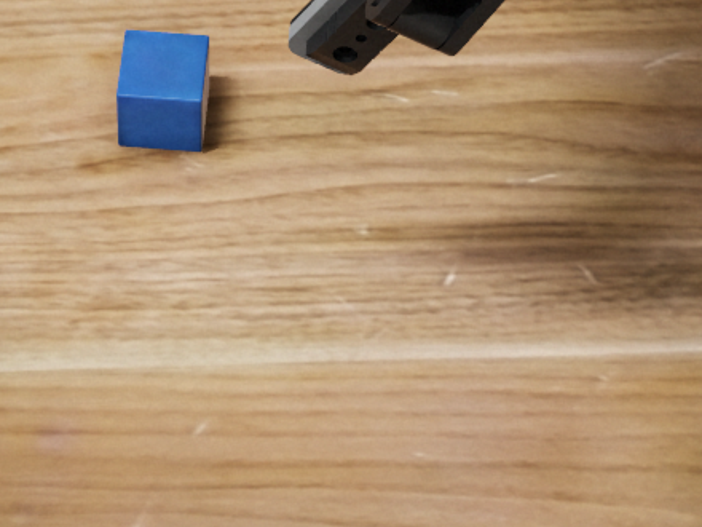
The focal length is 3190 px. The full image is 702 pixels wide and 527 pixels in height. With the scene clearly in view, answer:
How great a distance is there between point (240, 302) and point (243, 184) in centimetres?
4.3

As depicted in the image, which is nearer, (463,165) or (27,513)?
(27,513)

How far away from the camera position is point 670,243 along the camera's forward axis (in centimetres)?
94.3

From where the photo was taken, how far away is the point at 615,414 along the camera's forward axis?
2.981 ft

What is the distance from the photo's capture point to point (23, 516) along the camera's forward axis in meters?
0.882

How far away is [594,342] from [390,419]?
65 millimetres

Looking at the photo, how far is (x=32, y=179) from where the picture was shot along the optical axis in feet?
3.111

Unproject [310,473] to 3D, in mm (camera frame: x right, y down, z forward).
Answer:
(-11, 59, 894)

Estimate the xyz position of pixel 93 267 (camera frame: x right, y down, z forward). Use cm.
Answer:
(-7.5, 0.1, 93.1)

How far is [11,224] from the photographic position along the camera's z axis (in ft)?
3.079

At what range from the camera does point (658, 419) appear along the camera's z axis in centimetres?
90.8

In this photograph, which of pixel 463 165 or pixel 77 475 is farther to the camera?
pixel 463 165

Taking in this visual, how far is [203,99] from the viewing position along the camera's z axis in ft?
3.092

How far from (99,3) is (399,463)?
188mm

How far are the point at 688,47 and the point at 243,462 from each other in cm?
20.3

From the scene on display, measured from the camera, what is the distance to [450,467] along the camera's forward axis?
2.941ft

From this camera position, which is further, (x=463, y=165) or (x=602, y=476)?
(x=463, y=165)
